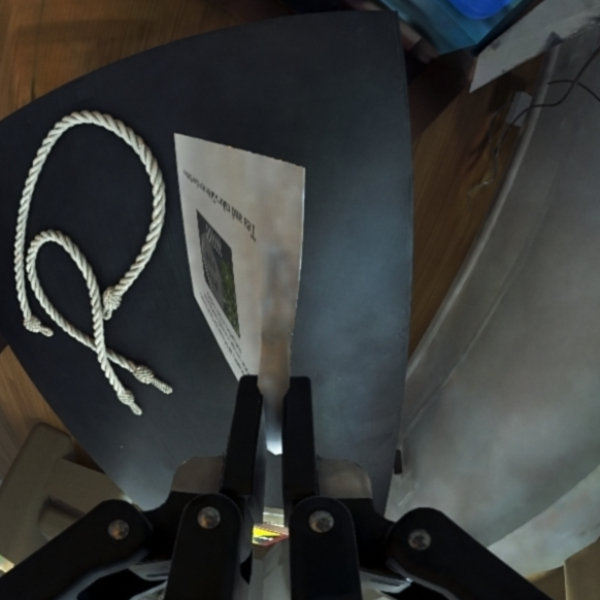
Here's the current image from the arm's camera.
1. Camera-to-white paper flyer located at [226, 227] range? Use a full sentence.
From the lens, the white paper flyer located at [226, 227] is about 13.4 centimetres away.
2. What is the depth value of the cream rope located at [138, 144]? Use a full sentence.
The cream rope located at [138, 144] sits 24.5 centimetres from the camera.
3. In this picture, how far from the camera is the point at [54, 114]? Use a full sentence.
Looking through the camera, the point at [54, 114] is about 22.8 centimetres away.
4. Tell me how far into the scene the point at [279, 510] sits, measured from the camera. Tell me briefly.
The depth of the point at [279, 510] is 59.0 centimetres.
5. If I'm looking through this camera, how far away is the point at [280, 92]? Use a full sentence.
The camera sees the point at [280, 92] at a depth of 23.5 centimetres.
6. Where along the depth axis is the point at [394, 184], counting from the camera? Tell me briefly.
The point at [394, 184] is at a depth of 27.5 centimetres.
